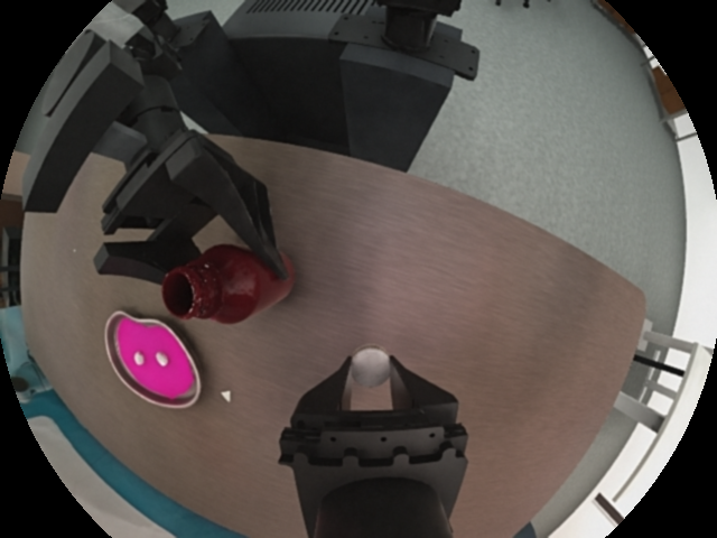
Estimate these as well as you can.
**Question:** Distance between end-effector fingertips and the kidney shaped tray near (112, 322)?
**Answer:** Approx. 36.9 centimeters

